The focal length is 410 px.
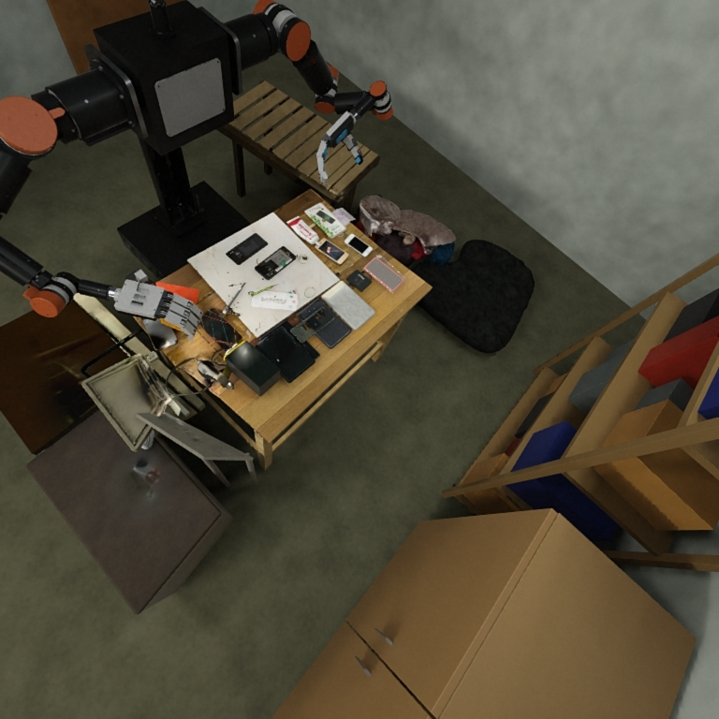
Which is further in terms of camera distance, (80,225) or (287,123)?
(80,225)

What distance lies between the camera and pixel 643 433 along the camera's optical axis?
119.3 centimetres

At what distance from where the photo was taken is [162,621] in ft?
5.574

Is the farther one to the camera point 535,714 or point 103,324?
point 103,324

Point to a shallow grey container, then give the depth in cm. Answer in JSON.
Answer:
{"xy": [132, 374], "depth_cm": 135.6}

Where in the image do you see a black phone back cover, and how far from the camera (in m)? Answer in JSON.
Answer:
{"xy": [241, 256], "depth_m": 1.573}

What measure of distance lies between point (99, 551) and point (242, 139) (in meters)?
1.917

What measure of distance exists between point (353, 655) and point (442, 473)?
0.991m

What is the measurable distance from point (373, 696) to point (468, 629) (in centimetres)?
36.4

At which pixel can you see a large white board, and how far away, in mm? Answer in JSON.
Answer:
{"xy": [313, 271], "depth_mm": 1613}

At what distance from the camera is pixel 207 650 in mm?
1691

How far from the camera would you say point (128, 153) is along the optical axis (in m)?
2.591

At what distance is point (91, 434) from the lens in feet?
4.657

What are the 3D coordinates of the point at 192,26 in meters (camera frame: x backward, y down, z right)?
(-1.188, -0.967, -0.485)

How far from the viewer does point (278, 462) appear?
80.25 inches

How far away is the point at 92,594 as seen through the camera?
1687 mm

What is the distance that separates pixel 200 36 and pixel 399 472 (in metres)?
1.916

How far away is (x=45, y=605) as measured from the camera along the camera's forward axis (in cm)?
164.4

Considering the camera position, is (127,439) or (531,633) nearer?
(531,633)

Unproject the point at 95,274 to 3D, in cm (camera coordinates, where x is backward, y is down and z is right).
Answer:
(-223.1, -46.2, -144.3)
